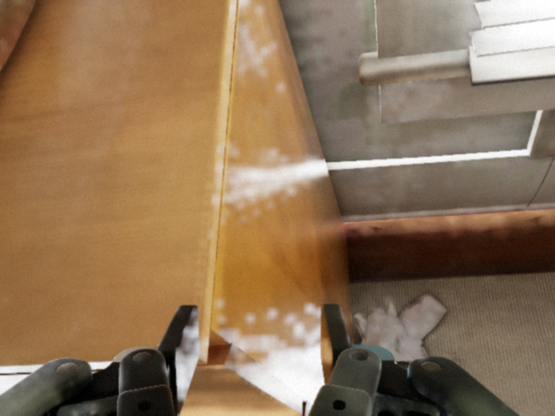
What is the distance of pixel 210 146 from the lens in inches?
12.25

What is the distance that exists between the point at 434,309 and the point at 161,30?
0.817 metres

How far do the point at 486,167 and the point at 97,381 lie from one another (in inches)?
37.54

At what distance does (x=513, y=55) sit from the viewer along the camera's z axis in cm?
60.8

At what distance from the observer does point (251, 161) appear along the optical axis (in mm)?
391

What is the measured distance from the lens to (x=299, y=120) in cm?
65.9

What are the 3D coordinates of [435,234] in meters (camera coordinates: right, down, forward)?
(0.366, 0.061, 1.105)

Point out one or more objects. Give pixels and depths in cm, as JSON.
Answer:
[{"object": "larger crumpled tissue", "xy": [424, 315], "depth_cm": 98.8}, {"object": "blind slat", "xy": [506, 35], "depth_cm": 58.9}]

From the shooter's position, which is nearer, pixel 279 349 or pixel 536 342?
pixel 279 349

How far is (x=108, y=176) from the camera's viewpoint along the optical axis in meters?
0.317

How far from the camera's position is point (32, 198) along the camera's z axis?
322mm

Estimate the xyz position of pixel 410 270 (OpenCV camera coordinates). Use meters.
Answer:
(0.299, 0.141, 1.075)

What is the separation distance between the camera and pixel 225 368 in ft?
0.929

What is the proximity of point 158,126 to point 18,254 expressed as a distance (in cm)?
12.0

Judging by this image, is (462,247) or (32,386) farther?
(462,247)

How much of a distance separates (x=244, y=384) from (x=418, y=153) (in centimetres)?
72.8

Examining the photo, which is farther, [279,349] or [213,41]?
[279,349]

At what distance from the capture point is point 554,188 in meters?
1.007
